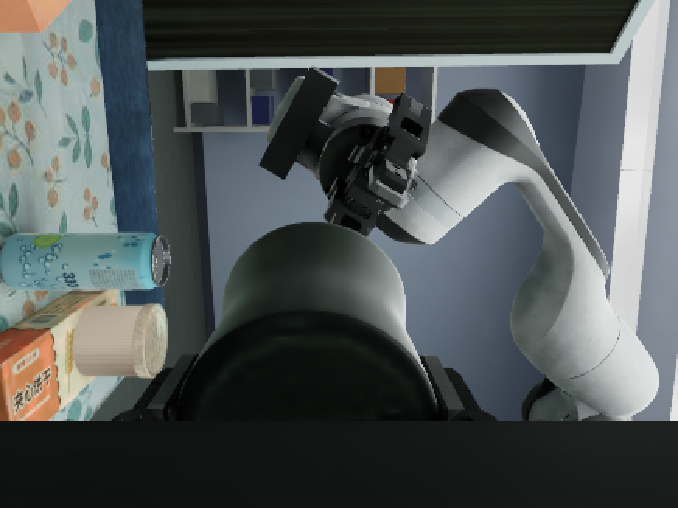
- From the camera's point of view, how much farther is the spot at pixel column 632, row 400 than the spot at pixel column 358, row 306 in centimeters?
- 41.4 cm
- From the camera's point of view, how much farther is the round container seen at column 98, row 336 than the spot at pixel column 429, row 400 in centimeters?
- 36.0 cm
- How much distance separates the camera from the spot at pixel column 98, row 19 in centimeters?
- 66.4 cm
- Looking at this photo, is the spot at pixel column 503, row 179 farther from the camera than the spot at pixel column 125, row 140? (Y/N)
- N
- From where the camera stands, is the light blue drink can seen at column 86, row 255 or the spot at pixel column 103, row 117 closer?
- the light blue drink can seen at column 86, row 255
